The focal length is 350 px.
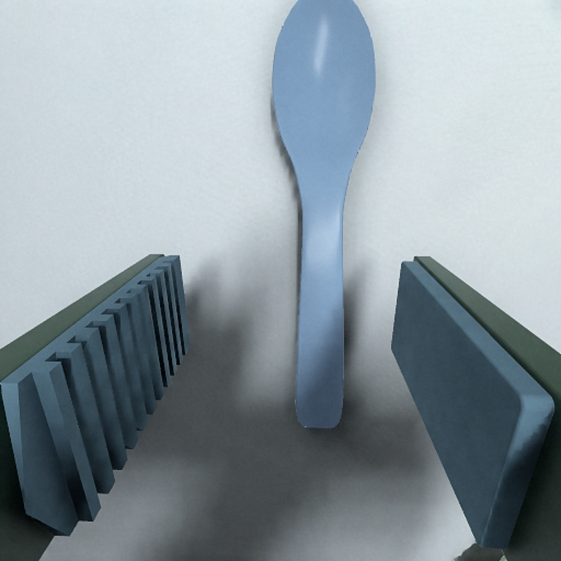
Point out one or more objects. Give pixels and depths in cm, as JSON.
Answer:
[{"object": "blue spoon", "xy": [336, 31], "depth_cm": 12.2}]

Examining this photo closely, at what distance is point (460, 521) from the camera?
0.433ft

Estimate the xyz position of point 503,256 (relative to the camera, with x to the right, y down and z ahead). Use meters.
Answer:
(0.083, -0.009, 0.129)

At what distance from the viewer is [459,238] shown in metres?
0.130

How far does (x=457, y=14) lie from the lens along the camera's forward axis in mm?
128

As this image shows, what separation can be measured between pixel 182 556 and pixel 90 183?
152 mm

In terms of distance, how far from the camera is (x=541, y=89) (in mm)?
127

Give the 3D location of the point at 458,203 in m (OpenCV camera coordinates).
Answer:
(0.066, -0.029, 0.129)

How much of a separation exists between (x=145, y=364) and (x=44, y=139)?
0.124 metres

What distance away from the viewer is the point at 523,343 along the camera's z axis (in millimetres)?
43

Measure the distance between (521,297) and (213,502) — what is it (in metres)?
0.142

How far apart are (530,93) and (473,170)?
0.034 meters

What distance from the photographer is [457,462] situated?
48 mm

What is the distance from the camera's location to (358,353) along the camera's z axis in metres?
0.133

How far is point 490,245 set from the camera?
0.423 feet
